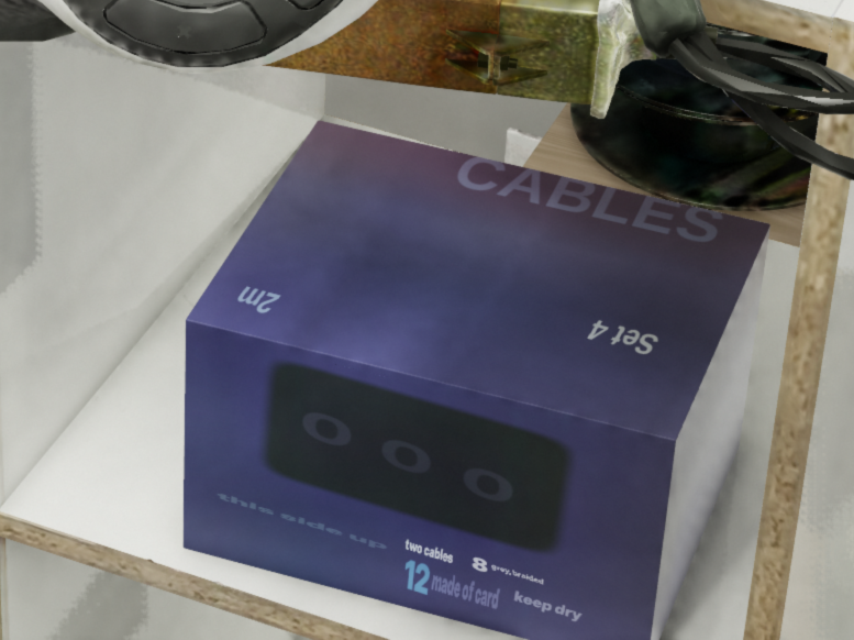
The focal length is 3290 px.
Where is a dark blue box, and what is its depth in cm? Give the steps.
Position in the image: (363, 321)
Edge pixels: (410, 607), (512, 165)
Size in pixels = sqrt((512 - 410)**2 + (607 - 165)**2) = 454 px
Real size ~ 16.9 cm
Depth = focal length * real size / size in pixels = 3290 * 16.9 / 454 = 122.5 cm
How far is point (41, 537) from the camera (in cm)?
121.9
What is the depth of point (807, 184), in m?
2.076
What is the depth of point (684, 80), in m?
2.030
